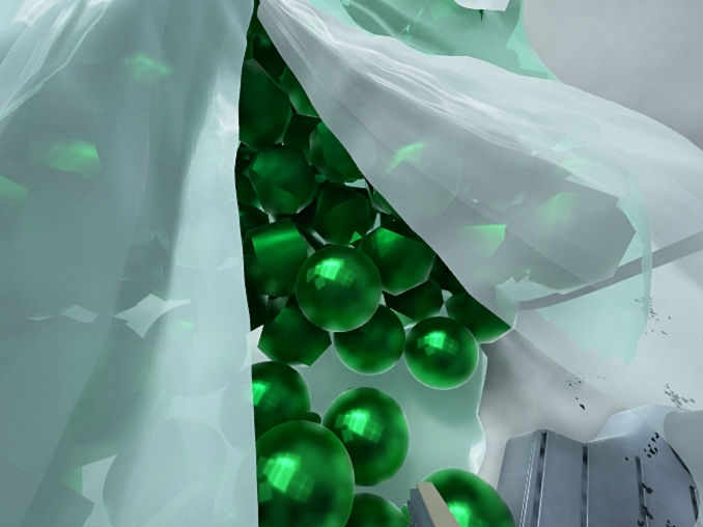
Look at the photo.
1. Estimate the distance from the fingertips to the green bauble at pixel <343, 295>. (Unit: centimeters)
6.8 centimetres
2. Sideways distance, fingertips to point <486, 388> in centimeters?
right 9.1 centimetres
3. Compute the distance between the fingertips and point <319, 219>. (Unit: centimeters)
13.5 centimetres
4. Would the gripper still be short of point <486, 388> after advancing 4.9 centimetres in the direction it points? True or false?
true
5. In the tool frame, what's the up-or-down component of the offset to point <486, 388> from the tool axis in centimeters?
up 1.6 centimetres
